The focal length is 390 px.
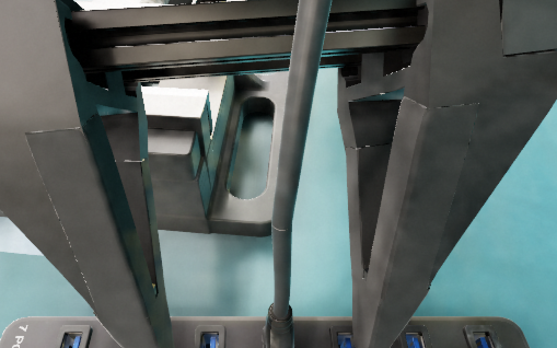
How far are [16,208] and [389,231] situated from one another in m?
0.075

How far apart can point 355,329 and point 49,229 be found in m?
0.086

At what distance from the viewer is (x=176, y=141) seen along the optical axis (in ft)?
0.465

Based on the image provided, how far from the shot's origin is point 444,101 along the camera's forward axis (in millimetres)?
72

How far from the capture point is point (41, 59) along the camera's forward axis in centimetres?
6.2

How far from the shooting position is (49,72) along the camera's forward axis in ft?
0.204

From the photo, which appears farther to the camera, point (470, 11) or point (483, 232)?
point (483, 232)

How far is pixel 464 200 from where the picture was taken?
8.3 cm

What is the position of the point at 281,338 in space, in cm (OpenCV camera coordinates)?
(0.1, 4.2, 9.9)

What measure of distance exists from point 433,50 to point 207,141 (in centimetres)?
10.3

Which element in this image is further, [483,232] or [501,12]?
[483,232]

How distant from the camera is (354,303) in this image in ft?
0.378

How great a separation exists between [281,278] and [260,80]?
0.542ft

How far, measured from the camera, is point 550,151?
0.711ft

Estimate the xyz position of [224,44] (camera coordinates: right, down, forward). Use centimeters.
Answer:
(-1.0, -2.4, 7.5)

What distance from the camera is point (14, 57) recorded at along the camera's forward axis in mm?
61

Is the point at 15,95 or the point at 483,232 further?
the point at 483,232
